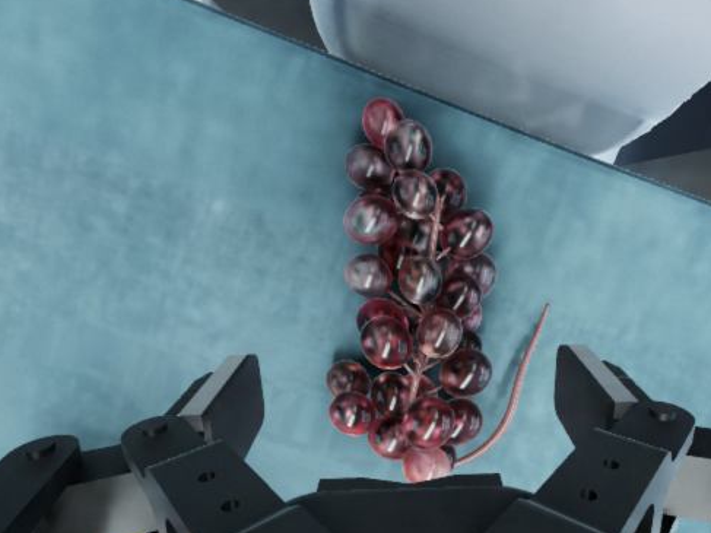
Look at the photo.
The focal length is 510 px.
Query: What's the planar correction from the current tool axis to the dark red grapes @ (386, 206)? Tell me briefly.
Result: You'd move 0.8 cm to the left and 4.3 cm up.
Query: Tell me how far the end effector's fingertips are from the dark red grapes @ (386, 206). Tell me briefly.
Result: The dark red grapes are 7.0 cm away.
